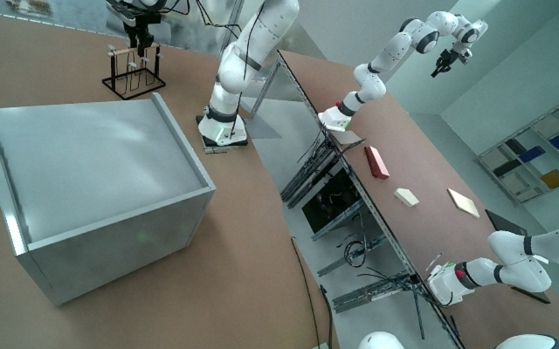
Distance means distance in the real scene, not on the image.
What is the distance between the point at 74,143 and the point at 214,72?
1.080 meters

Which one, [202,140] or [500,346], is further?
[202,140]

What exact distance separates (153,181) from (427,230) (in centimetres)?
151.9

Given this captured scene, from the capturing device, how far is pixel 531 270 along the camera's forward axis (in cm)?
102.4

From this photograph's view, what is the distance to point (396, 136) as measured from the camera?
209.2cm

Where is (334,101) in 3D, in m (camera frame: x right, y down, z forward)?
(0.415, -0.554, 1.965)

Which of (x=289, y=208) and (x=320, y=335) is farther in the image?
(x=289, y=208)

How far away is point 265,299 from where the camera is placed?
2.853ft

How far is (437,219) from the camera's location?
1.638m

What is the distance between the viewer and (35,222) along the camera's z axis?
44.5cm

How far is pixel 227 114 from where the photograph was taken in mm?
1063

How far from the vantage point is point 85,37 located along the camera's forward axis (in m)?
1.206

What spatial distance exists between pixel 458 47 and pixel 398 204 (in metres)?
1.047

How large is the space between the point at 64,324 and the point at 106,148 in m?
0.441

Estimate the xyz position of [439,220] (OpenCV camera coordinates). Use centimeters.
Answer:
(102.0, 29.2, 164.6)

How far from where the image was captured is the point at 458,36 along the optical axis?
5.001ft

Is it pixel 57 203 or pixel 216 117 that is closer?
pixel 57 203

